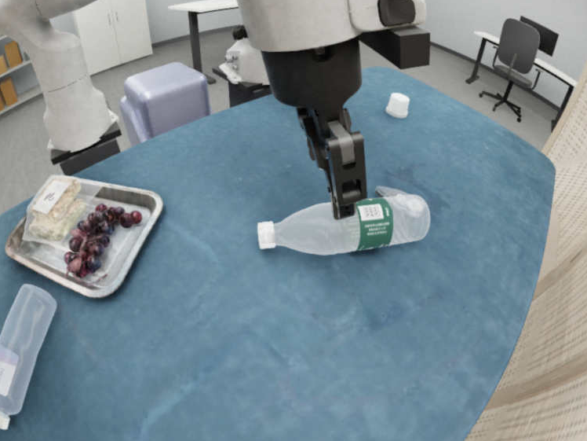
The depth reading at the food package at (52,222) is 31.9 centimetres.
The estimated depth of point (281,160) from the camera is 50.0 centimetres.
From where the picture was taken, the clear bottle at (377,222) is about 34.2 centimetres away.
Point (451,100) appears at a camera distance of 78.7 centimetres.
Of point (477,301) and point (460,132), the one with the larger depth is point (460,132).
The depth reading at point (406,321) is 32.0 centimetres.
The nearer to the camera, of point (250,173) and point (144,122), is point (250,173).
